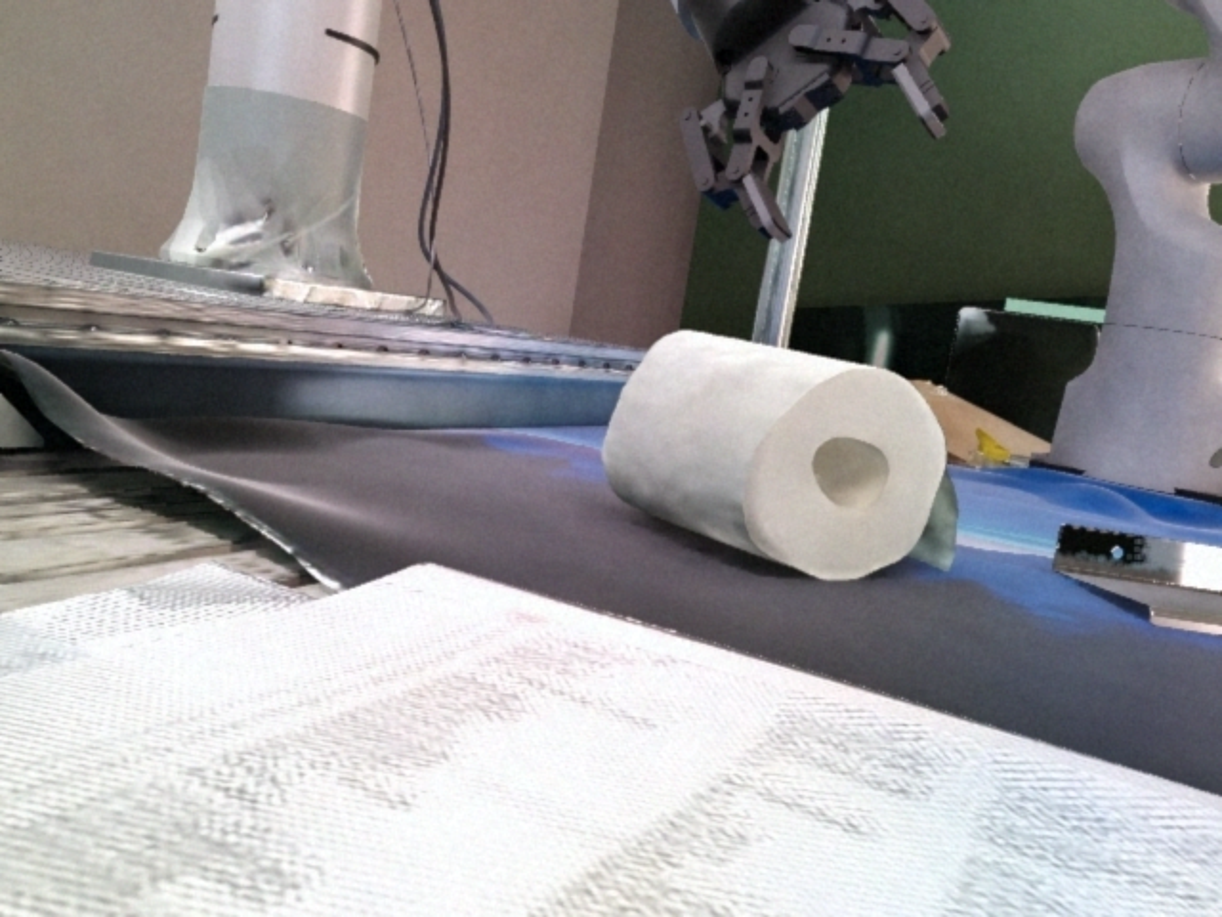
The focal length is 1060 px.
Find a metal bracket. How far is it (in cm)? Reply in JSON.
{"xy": [1182, 598], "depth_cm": 51.0}
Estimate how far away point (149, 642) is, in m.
0.253
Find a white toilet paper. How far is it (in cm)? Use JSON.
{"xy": [749, 459], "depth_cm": 41.8}
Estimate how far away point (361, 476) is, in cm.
51.5
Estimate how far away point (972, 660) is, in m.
0.360
